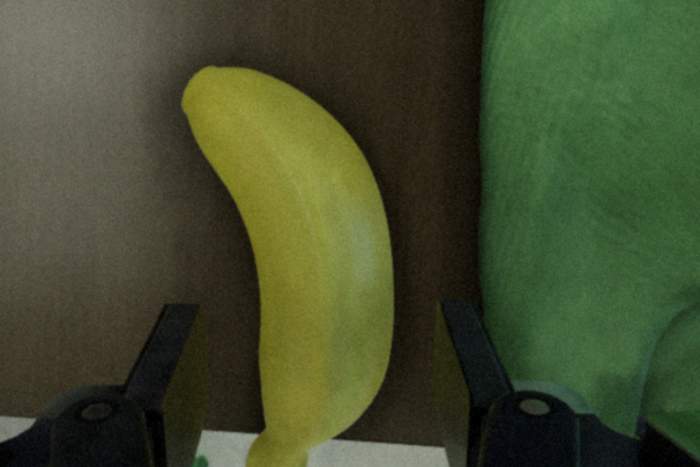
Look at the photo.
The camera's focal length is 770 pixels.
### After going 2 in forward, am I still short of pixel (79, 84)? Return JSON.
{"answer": false}

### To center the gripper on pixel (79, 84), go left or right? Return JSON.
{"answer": "left"}

